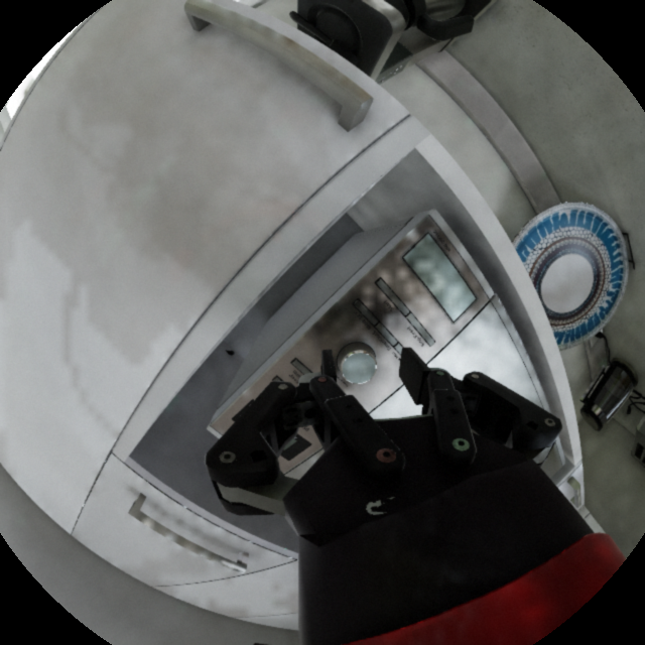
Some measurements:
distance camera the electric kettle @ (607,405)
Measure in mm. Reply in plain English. Its depth is about 514 millimeters.
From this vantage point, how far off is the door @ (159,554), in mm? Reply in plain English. It's about 287 millimeters away.
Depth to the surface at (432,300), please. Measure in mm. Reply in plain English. The depth is 185 millimeters.
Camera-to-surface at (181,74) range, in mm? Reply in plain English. Somewhere near 114 millimeters.
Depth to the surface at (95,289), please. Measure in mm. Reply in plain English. About 158 millimeters from the camera.
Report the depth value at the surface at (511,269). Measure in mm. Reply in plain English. Somewhere near 166 millimeters.
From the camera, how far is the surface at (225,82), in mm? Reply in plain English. Around 121 millimeters.
